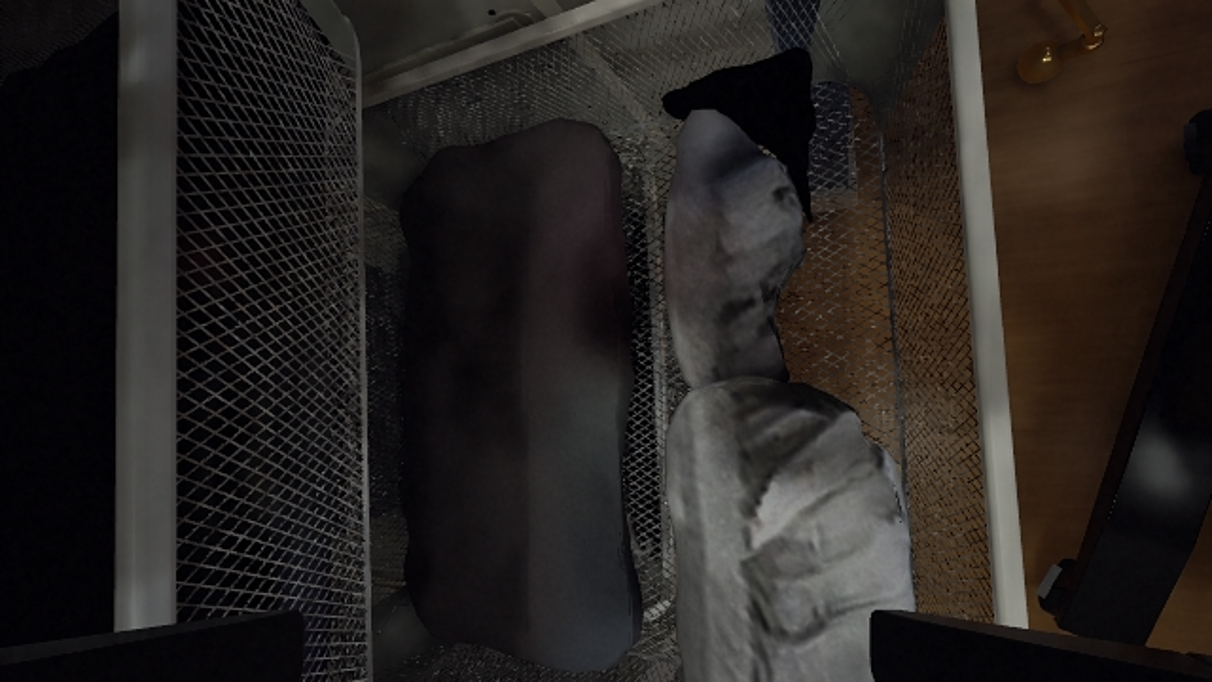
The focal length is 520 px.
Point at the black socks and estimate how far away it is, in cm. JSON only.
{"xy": [775, 110], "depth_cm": 30.6}
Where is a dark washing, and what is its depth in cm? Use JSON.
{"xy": [542, 199], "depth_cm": 36.4}
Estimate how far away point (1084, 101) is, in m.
0.68
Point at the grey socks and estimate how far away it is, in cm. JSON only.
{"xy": [709, 232], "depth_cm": 30.8}
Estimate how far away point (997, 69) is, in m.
0.72
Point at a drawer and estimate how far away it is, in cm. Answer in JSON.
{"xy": [866, 42], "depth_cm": 29.4}
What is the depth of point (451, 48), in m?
0.33
